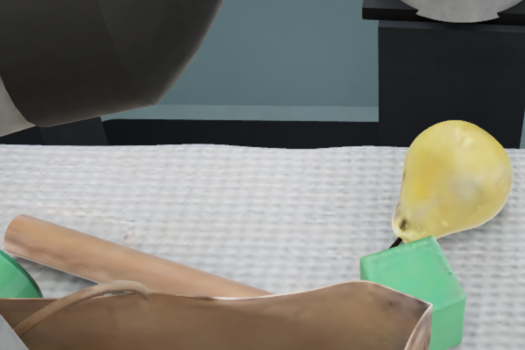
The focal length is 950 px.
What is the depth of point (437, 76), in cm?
88.5
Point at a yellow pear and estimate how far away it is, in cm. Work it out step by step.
Position in the image: (473, 167)
Opposite edges: (445, 235), (468, 122)
Apparent size = √((468 − 445)² + (235 − 122)²) = 115 px
Actual size ≈ 7.9 cm
Depth = focal length × actual size / apparent size = 950 × 7.9 / 115 = 65.3 cm
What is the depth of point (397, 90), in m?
0.903
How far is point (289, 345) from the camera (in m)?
0.357
